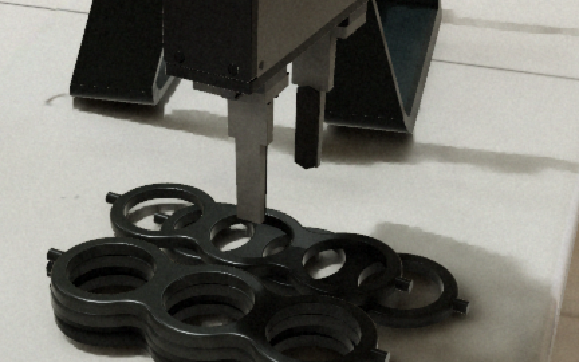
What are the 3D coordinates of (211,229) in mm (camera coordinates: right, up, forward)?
(-43, -27, 676)

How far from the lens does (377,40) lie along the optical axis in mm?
759

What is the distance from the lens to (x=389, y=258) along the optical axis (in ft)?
2.151

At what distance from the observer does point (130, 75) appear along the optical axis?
806 mm

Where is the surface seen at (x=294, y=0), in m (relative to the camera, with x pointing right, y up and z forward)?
(0.002, 0.080, 0.550)

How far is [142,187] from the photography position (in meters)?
0.714

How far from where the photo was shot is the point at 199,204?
0.706m

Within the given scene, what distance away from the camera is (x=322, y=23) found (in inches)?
23.04

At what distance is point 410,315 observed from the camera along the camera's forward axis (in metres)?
0.623

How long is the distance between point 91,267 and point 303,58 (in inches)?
6.04

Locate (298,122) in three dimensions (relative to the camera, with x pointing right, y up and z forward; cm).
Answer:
(0.5, 3.1, 65.7)

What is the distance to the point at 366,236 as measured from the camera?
0.673 metres

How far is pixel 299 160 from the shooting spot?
667mm

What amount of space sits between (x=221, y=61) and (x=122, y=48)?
0.279 metres

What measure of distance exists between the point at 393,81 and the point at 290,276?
180 mm
